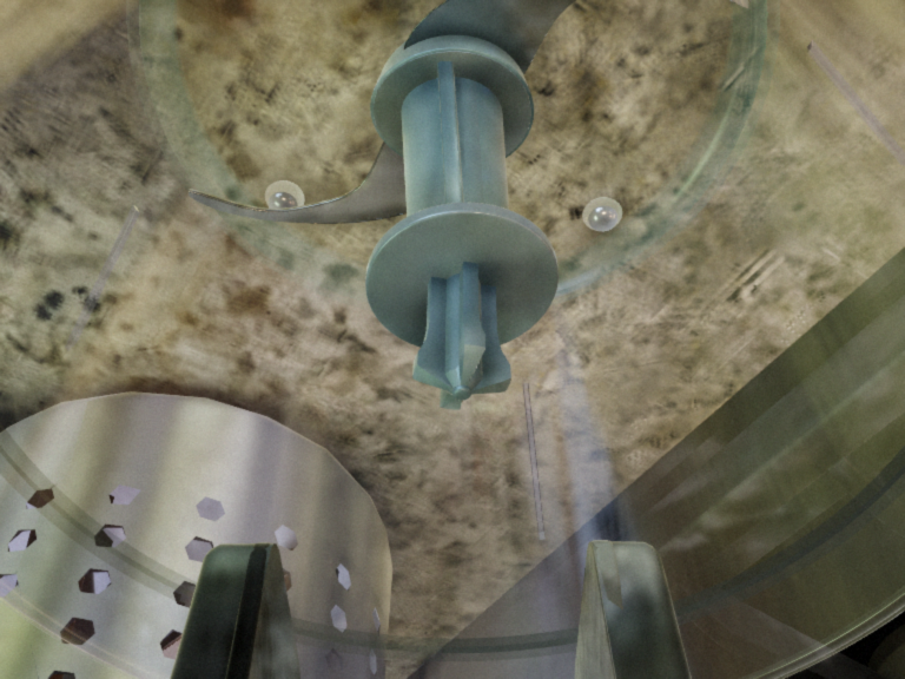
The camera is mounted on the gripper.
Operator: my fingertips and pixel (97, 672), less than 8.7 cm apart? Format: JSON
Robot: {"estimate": false}
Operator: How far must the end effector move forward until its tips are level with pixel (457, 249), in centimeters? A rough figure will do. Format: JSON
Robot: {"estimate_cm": 5}
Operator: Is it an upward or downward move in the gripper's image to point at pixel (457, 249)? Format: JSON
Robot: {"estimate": "up"}
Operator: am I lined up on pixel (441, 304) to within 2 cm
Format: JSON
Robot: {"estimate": true}
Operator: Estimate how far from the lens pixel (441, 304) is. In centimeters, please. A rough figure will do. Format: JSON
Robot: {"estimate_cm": 14}
